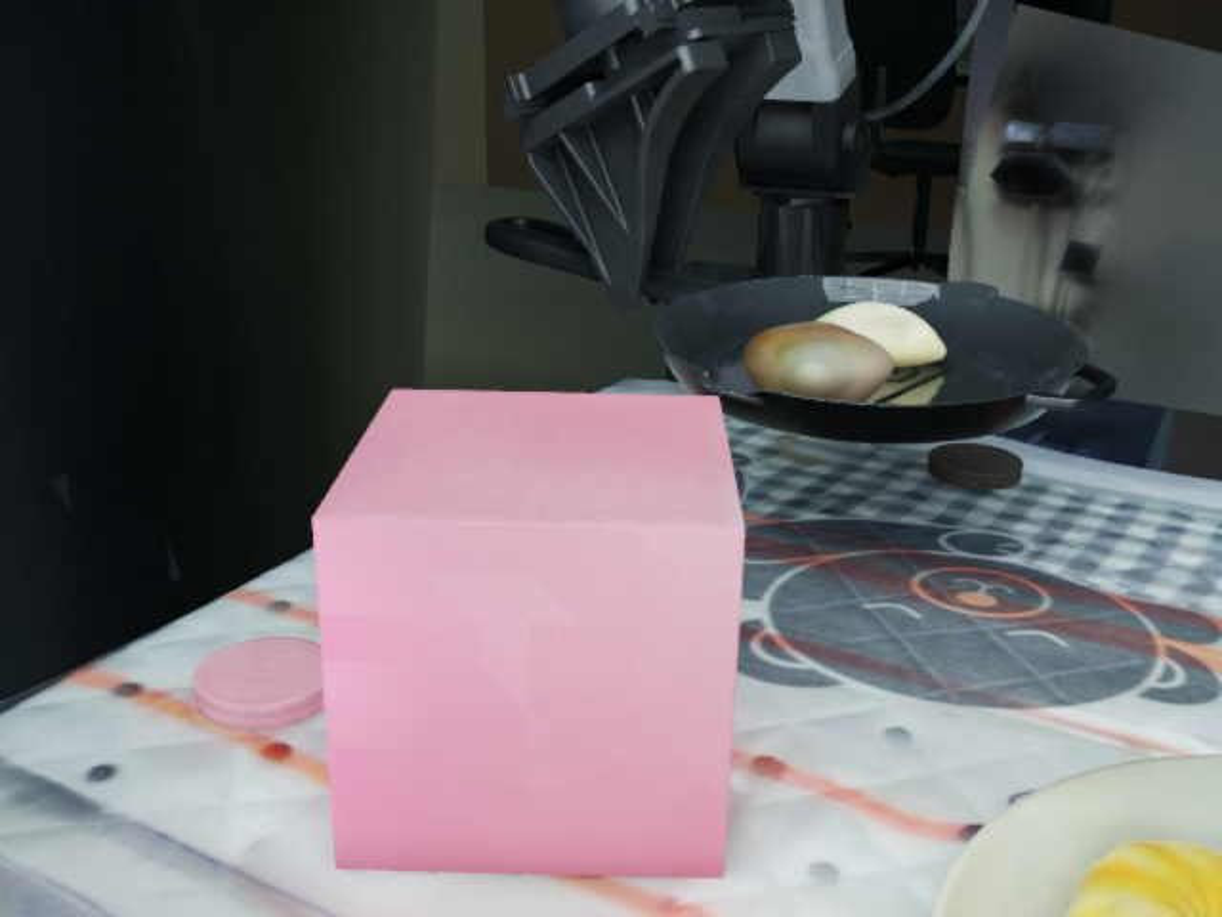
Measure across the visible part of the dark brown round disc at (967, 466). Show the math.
Real size: about 4.3 cm
Edges: (927, 466), (1022, 466)
Size in the image = 1022 - 927 = 95 px
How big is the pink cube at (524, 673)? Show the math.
Real size: about 13.4 cm
Edges: (520, 873), (531, 391)
Size in the image = sqrt((531 - 520)^2 + (873 - 391)^2) = 482 px
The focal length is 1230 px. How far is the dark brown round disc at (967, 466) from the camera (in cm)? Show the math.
Depth = focal length * real size / size in the image = 1230 * 4.3 / 95 = 55.7 cm
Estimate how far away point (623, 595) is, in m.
0.289
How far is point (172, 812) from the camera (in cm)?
33.9
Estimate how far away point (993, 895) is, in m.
0.287
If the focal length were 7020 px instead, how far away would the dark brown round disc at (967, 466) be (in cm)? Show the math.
Depth = focal length * real size / size in the image = 7020 * 4.3 / 95 = 317.7 cm
